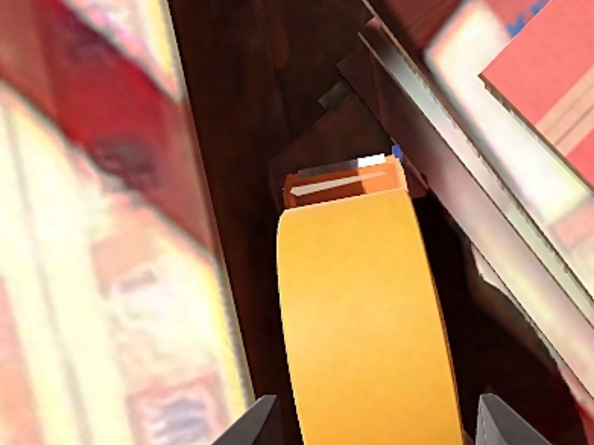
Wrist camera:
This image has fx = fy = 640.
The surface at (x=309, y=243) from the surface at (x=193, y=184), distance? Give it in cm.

4.7 centimetres

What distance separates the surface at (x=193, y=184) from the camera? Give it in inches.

9.3 inches

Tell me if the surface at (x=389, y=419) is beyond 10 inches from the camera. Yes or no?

No

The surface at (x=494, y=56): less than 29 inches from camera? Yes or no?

Yes

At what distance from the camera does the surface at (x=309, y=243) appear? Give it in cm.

23.7 centimetres

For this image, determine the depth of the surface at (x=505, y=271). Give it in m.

0.360 metres

